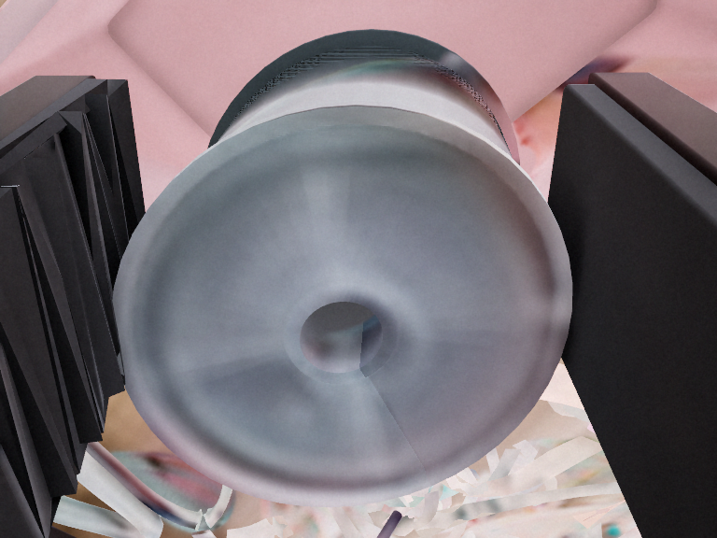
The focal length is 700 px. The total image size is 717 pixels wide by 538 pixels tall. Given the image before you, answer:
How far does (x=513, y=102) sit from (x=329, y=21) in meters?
0.047

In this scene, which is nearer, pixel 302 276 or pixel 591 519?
pixel 302 276

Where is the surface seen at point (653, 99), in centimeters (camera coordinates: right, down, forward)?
(2.8, -1.6, 6.6)

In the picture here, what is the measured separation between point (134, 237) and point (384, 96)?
0.028 m

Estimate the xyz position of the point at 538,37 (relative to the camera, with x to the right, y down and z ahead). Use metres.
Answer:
(0.041, -0.053, 0.160)

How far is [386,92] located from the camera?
0.072 metres

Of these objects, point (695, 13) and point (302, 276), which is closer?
point (302, 276)

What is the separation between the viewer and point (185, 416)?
0.078 meters

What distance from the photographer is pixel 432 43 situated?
0.093 metres

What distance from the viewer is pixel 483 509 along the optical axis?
21.3cm

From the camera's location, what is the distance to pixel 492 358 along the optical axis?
0.075 metres

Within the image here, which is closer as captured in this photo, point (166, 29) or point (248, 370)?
point (248, 370)

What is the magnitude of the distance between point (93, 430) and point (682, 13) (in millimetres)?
140

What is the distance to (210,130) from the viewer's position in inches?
6.65

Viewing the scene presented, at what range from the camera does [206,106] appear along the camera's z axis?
16.6cm

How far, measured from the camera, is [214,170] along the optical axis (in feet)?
0.212
